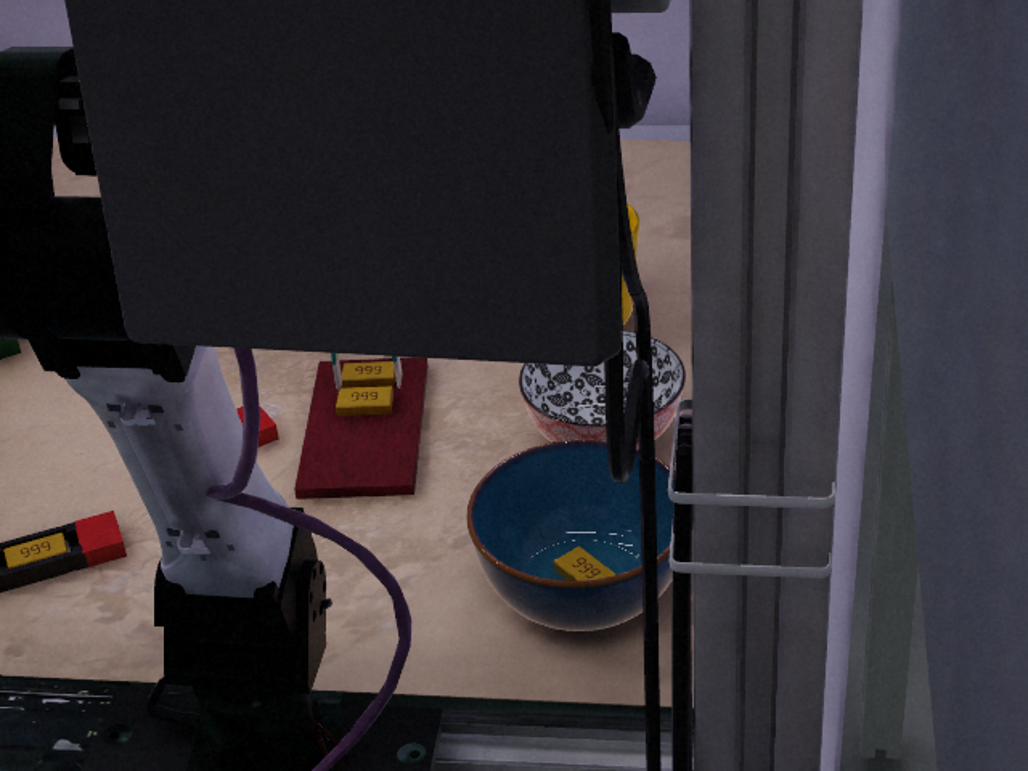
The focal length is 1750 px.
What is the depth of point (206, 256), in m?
0.49
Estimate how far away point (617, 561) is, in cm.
114.3
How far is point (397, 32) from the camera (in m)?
0.39
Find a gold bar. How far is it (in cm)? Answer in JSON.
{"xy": [357, 403], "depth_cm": 128.3}
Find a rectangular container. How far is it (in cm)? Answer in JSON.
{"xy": [93, 543], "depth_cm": 118.2}
